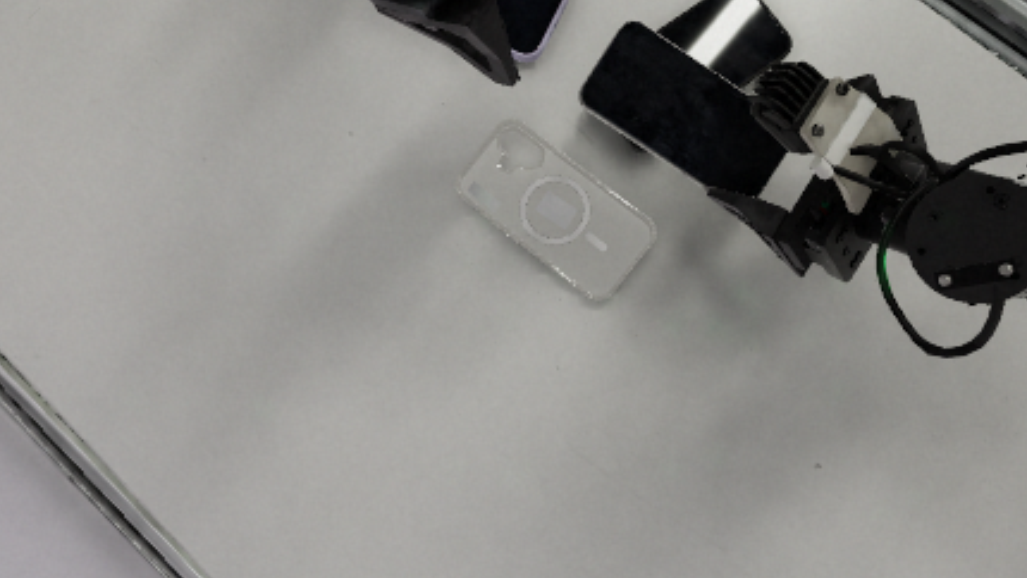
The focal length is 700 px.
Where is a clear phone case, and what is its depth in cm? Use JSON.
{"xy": [581, 213], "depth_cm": 54.5}
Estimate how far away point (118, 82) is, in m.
0.593
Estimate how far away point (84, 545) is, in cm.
51.5
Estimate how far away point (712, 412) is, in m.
0.519
